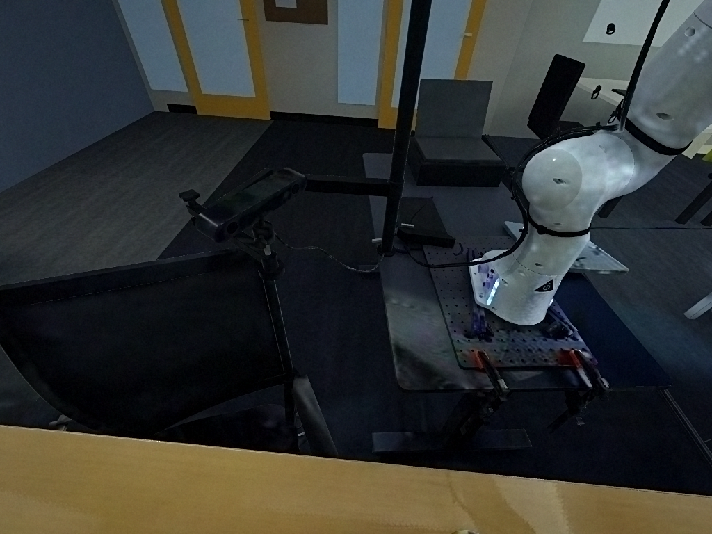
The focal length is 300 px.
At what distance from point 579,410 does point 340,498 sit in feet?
1.777

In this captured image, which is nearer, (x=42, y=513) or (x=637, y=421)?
(x=42, y=513)

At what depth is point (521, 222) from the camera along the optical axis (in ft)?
3.455

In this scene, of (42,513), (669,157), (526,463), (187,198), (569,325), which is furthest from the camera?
(526,463)

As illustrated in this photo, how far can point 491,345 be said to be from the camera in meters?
0.661

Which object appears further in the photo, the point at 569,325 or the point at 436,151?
the point at 436,151

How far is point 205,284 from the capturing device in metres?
0.559

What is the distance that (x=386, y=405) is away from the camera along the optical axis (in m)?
1.278

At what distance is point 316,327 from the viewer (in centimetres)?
155.5

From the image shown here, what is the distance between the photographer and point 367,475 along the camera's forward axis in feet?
1.383

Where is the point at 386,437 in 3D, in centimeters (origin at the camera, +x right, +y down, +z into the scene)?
(11.7, 64.7, 111.8)

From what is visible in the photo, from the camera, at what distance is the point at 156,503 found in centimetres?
38.9

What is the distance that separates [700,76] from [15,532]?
966 millimetres

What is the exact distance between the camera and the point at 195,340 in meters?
0.600

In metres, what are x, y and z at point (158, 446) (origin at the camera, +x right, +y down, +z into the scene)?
(-0.292, 0.265, 0.436)

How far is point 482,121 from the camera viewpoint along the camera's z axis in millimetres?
1320

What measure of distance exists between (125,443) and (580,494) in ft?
2.172

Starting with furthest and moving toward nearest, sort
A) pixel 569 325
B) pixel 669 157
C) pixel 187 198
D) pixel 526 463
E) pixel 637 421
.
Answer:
pixel 637 421, pixel 526 463, pixel 569 325, pixel 187 198, pixel 669 157

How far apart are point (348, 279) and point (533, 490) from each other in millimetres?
1454

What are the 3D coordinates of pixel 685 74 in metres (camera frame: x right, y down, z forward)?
(0.375, -0.219, 0.336)

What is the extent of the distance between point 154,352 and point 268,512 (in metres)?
0.380

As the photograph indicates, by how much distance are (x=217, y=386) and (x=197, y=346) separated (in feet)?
0.509

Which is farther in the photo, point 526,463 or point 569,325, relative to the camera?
point 526,463
